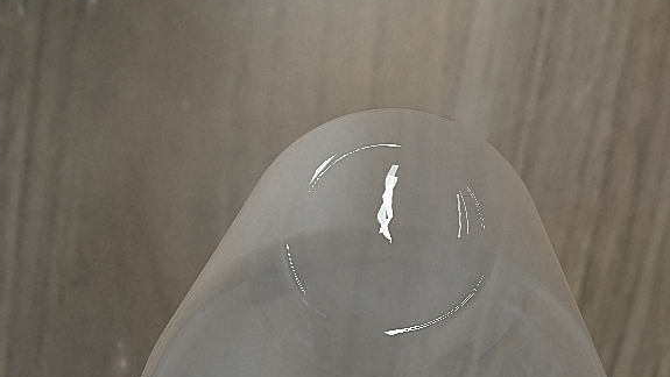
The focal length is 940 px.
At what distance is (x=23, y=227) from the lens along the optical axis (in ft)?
0.713

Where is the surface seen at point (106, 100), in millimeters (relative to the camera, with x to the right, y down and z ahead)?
(-49, -19, 208)

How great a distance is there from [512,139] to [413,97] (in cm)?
2.3

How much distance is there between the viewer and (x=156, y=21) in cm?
20.2

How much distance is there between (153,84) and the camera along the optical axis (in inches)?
8.11

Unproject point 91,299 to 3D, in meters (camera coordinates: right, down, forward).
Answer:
(-0.055, 0.025, 0.220)

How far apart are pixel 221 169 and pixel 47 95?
0.134 feet

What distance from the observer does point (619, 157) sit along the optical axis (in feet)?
0.660

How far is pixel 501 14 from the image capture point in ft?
0.641

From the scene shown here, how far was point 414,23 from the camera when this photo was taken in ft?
0.648

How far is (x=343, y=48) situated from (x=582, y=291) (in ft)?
0.251

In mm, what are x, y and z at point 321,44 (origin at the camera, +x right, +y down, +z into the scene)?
(-3, -31, 201)

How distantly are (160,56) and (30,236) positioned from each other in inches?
2.02

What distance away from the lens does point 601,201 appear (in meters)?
0.204

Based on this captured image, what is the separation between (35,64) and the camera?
0.679ft

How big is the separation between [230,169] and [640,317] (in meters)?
0.098

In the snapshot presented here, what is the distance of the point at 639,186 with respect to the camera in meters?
0.203
